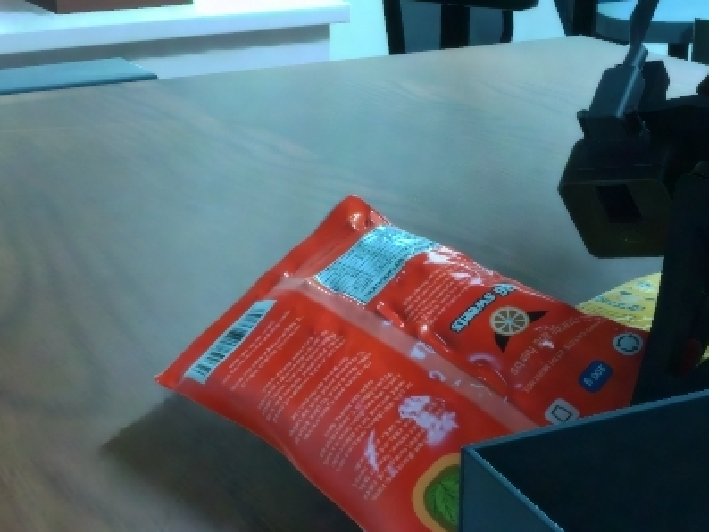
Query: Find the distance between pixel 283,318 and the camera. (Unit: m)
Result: 0.422 meters
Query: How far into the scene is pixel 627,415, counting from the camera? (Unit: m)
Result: 0.307 meters
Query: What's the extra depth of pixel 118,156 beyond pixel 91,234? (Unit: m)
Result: 0.152 meters
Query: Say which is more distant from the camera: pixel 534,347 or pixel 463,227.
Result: pixel 463,227
